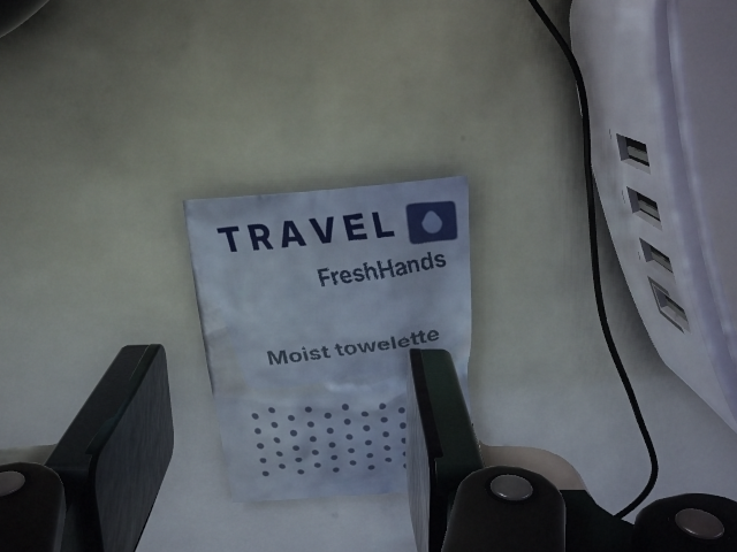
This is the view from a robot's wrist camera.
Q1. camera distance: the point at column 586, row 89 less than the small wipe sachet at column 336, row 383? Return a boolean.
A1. true

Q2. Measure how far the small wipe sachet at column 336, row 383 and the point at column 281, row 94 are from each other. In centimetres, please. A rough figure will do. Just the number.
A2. 6

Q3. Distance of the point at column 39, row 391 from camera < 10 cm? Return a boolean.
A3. false

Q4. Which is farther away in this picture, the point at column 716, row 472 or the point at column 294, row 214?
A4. point at column 716, row 472

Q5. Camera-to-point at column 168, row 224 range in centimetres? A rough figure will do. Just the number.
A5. 16

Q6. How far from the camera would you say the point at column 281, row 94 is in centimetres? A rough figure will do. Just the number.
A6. 15

